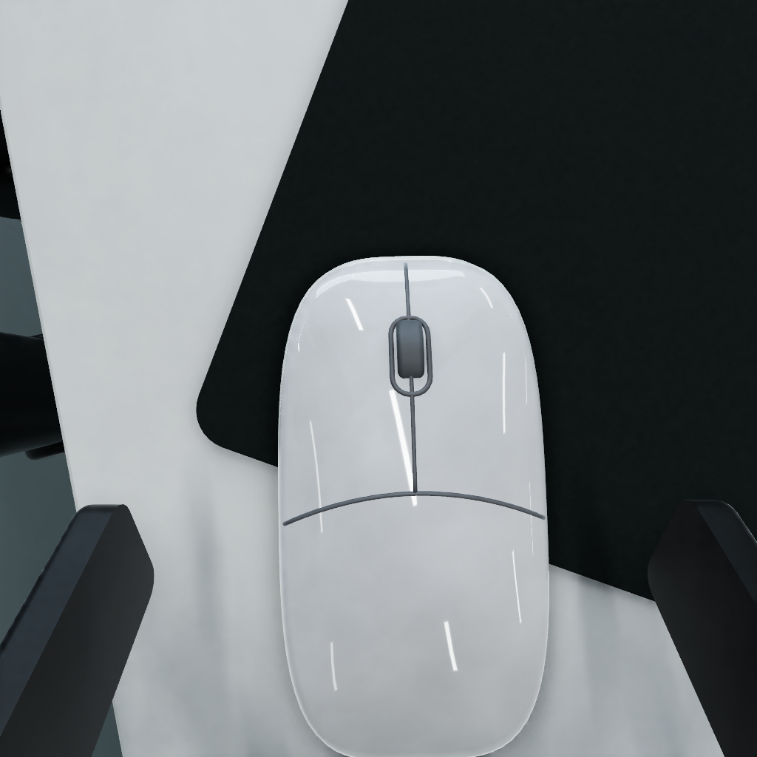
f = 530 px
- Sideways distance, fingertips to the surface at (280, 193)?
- Should be 2.8cm left.
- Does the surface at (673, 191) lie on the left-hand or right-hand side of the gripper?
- Right, as far as I can tell.
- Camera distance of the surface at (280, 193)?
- Estimated at 13.4cm.
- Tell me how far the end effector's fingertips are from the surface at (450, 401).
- Something like 2.1cm.
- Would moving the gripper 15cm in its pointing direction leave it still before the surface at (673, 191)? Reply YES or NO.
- NO
